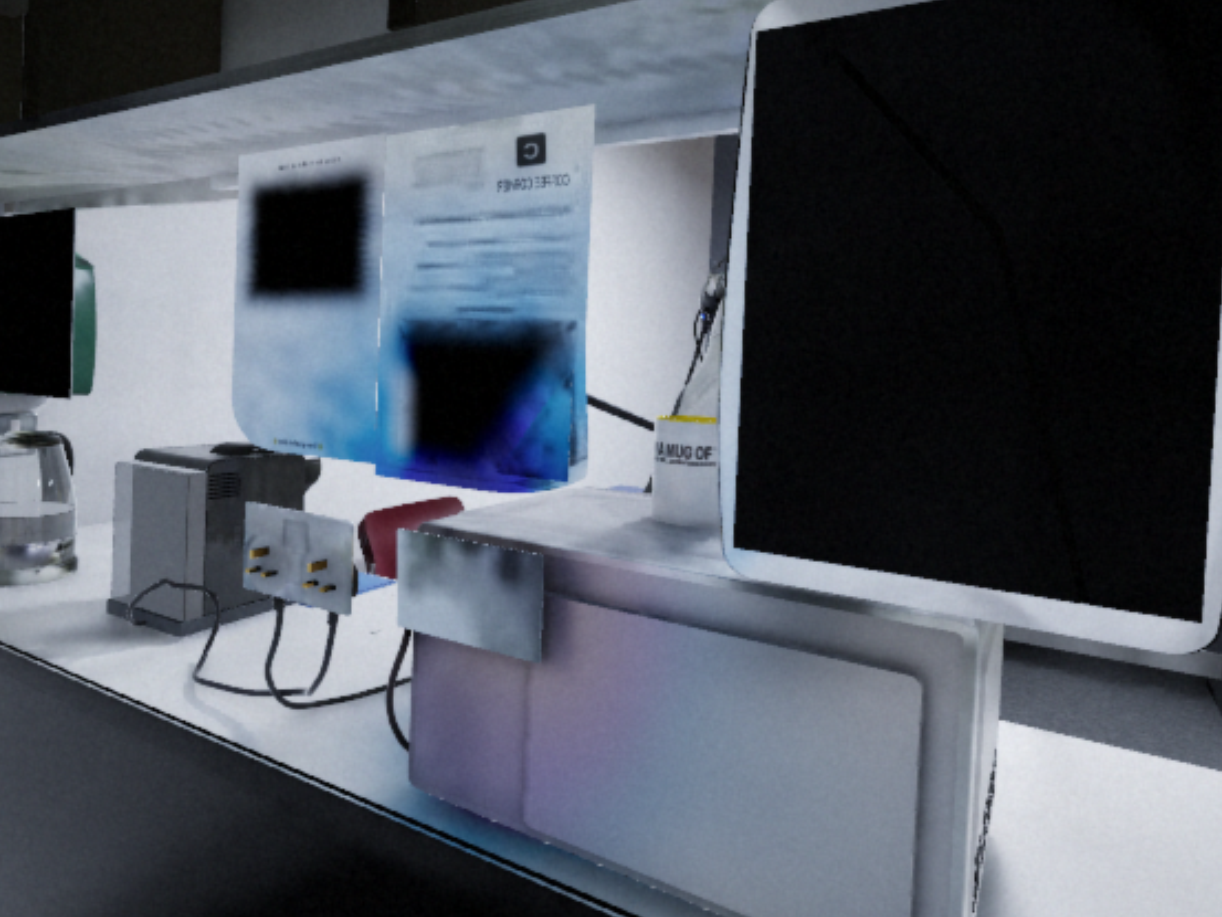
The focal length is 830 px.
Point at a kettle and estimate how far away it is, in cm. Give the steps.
Pixel: (18, 524)
Opposite edges: (20, 431), (20, 585)
Size in the image = 585 - 431 = 154 px
Real size ≈ 25.1 cm
Distance = focal length · real size / size in the image = 830 · 25.1 / 154 = 135.3 cm
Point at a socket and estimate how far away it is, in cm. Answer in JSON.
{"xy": [460, 608], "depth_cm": 67.5}
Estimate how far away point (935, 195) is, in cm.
48.6
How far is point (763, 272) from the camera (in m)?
0.541
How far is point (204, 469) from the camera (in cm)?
114.8
